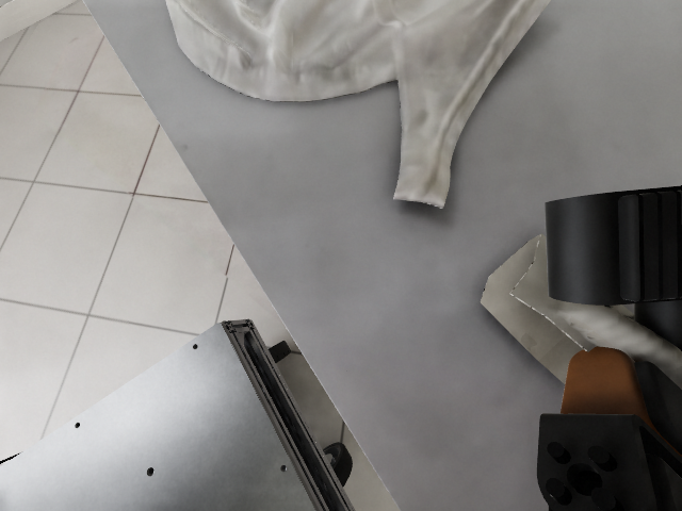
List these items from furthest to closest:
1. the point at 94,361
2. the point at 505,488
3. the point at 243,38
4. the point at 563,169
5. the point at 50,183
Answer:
the point at 50,183 > the point at 94,361 > the point at 243,38 > the point at 563,169 > the point at 505,488

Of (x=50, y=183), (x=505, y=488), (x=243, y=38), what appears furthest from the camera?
(x=50, y=183)

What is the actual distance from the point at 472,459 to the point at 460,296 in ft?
0.229

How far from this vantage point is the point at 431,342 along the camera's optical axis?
112mm

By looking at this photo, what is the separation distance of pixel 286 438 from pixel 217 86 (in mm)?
499

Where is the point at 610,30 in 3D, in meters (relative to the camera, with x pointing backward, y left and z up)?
(-0.148, -0.173, 0.145)

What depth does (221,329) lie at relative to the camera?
0.432m

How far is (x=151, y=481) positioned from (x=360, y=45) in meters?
0.650

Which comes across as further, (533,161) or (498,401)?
(533,161)

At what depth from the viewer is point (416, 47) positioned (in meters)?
0.141

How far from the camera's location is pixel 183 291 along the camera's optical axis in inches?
34.45

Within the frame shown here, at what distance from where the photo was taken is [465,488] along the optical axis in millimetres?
97

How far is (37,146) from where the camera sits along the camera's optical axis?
1086 mm

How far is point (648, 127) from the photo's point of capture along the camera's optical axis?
130 millimetres

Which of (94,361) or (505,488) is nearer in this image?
(505,488)

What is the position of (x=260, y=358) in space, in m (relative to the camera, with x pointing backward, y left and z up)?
(-0.505, 0.177, -0.226)

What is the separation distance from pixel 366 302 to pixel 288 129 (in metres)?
0.118

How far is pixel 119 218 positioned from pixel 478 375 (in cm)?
133.1

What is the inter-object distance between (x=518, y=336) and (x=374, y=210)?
0.091 m

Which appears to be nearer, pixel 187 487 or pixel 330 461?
pixel 187 487

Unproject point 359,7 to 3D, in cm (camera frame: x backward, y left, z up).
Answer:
(-14.8, -1.2, 15.9)

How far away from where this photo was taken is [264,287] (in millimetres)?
123

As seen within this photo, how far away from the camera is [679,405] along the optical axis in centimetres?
5.8
